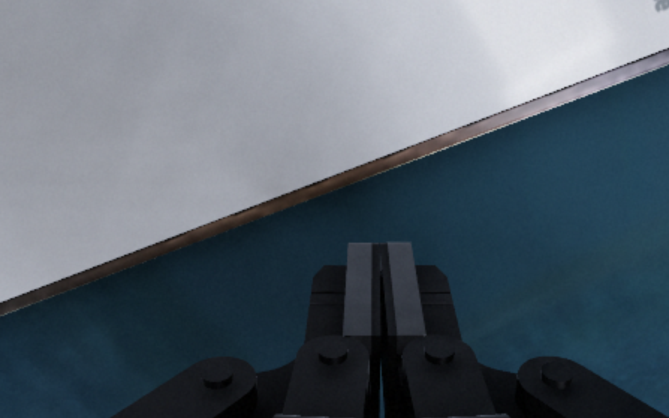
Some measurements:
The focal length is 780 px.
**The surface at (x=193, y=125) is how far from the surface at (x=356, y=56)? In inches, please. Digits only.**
1.6

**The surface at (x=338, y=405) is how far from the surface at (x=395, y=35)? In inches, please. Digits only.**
3.4

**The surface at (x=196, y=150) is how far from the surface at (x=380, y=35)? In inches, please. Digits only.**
2.0

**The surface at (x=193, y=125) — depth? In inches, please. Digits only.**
7.1

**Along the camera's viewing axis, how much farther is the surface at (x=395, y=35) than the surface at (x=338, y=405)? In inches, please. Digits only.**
2.1

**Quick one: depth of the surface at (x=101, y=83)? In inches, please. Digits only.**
7.0

